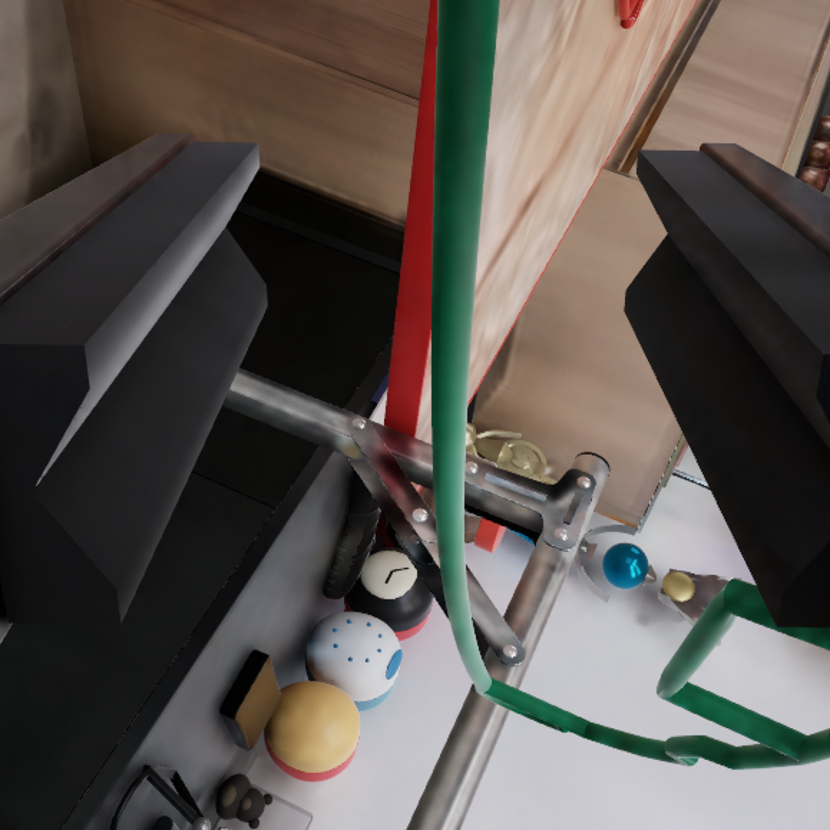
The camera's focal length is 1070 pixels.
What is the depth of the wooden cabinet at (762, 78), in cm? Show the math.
Actual size ≈ 14.9 cm
Endpoints: (693, 53), (805, 94)
Size in the image = √((805 − 693)² + (94 − 53)²) = 119 px
Depth = focal length × actual size ÷ size in the image = 1070 × 14.9 ÷ 119 = 134.0 cm
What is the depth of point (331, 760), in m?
1.240
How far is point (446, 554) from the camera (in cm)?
20.9
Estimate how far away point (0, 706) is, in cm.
90.3
